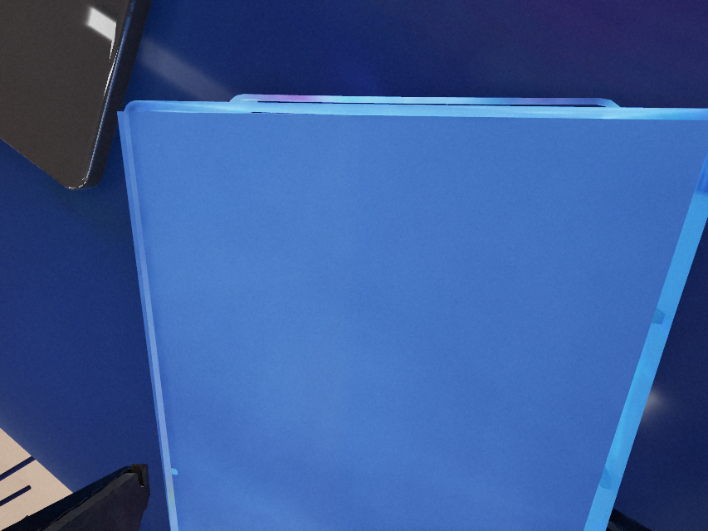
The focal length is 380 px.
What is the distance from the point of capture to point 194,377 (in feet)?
0.255

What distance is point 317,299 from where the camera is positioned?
6.4cm

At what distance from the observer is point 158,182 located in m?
0.067

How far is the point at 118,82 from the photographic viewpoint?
110mm

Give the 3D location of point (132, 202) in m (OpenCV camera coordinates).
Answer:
(-0.042, -0.012, 0.070)

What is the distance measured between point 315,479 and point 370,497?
11 mm

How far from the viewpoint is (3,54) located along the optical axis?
11.6 cm

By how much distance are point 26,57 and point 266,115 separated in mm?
113

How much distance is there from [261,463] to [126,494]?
29 mm

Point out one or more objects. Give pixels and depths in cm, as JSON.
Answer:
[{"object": "blue plastic bin", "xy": [349, 276], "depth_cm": 6.1}]

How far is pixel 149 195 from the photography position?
68 millimetres

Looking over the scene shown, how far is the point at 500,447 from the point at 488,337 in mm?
19

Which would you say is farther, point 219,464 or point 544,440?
point 219,464

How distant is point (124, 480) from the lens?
0.077 metres

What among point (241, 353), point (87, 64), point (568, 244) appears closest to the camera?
point (568, 244)

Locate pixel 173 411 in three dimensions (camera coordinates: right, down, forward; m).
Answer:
(-0.040, 0.032, 0.083)

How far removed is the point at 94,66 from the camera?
108 mm

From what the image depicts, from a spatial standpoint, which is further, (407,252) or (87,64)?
(87,64)
